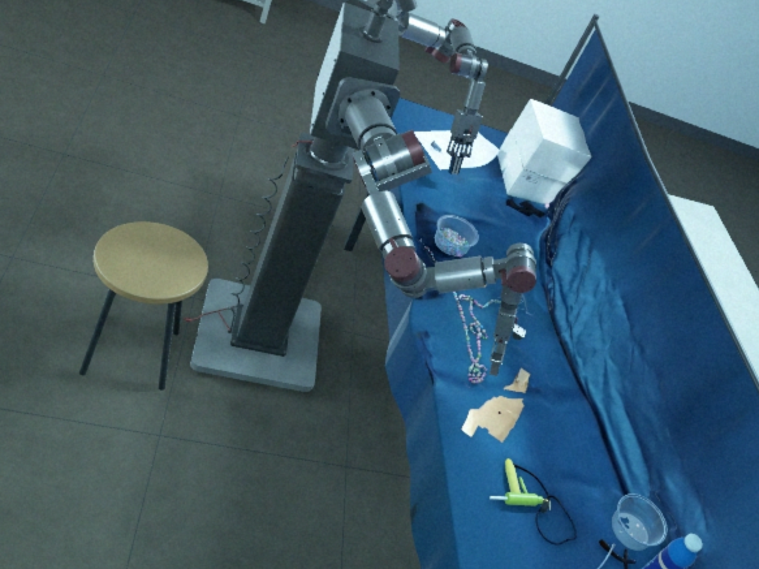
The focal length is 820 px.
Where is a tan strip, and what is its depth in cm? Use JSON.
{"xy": [509, 417], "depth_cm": 218.2}
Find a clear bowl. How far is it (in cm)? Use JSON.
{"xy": [461, 224], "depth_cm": 262.5}
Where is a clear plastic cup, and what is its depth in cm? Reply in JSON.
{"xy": [642, 513], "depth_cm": 211.3}
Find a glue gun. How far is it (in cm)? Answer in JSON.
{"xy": [514, 492], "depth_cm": 198.9}
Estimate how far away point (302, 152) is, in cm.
241.9
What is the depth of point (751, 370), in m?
1.902
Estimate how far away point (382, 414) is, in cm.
296.3
